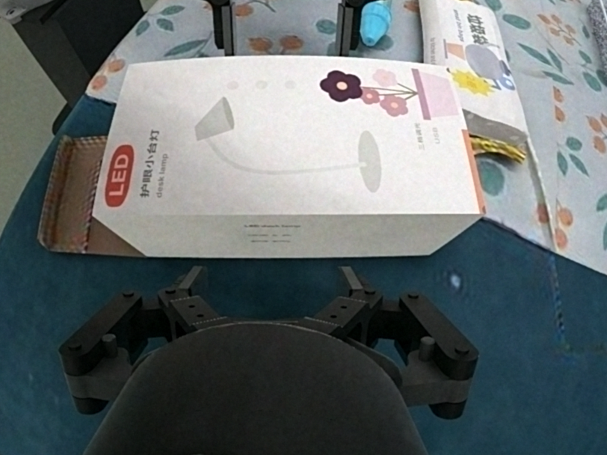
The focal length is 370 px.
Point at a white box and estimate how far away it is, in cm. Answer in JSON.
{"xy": [374, 142], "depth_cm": 18.1}
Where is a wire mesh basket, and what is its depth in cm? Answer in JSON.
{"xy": [596, 24], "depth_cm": 36.0}
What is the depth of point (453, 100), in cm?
19.2
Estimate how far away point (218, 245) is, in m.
0.218
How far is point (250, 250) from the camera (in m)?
0.229
